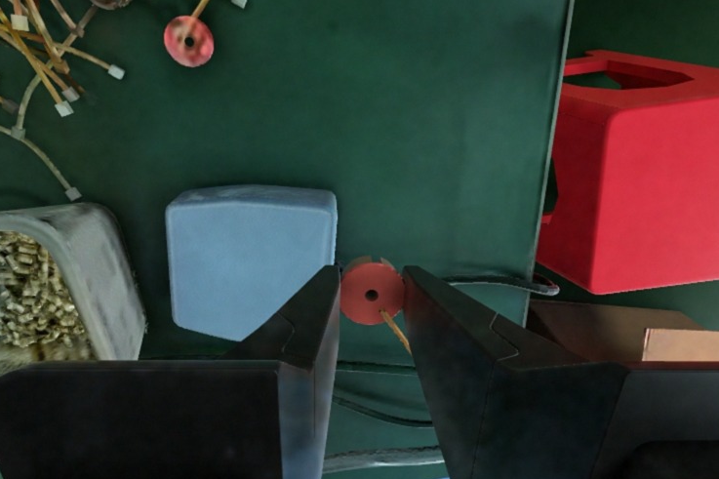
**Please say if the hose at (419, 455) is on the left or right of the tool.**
right

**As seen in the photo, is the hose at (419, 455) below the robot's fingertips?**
yes

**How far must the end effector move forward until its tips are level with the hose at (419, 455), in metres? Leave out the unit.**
0.046

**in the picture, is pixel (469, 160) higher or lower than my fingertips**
higher

